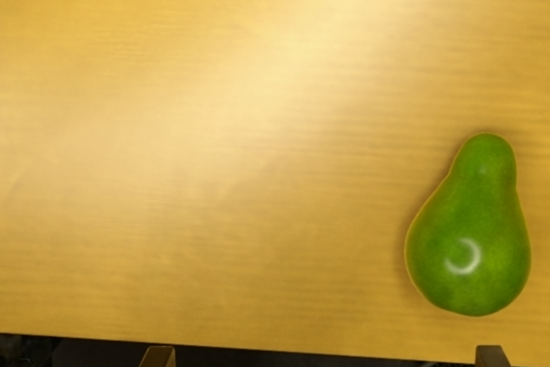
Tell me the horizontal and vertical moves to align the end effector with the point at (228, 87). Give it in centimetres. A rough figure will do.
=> left by 5, then up by 6
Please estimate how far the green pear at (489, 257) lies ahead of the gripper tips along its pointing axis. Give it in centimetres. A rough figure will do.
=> 12
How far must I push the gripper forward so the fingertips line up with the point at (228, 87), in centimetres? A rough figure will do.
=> 19
